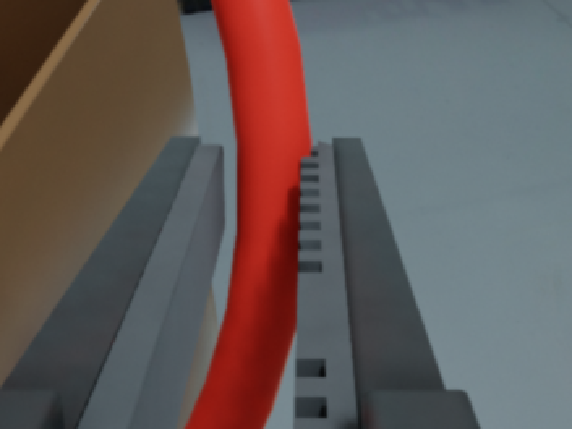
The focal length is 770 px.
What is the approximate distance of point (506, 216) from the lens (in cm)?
138.1

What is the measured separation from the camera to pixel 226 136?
1560mm

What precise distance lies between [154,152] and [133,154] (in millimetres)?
39

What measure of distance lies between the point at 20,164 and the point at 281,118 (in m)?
0.27

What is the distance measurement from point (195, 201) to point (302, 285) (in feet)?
0.07

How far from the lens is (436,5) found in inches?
75.21

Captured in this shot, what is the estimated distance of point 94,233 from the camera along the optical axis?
0.42m

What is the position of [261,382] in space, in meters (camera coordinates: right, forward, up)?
(-0.003, 0.095, -0.019)

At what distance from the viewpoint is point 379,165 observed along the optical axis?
1.49 metres

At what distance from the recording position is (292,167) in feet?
0.29

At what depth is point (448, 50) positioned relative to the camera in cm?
176.1

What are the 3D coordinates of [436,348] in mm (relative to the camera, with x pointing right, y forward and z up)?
(229, 1193, -196)

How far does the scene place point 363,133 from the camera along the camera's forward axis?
1.55 m

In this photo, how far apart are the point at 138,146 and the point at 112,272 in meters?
0.42

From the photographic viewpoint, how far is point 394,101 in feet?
5.34

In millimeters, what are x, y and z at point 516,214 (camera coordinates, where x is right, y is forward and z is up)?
(415, 1383, 5)
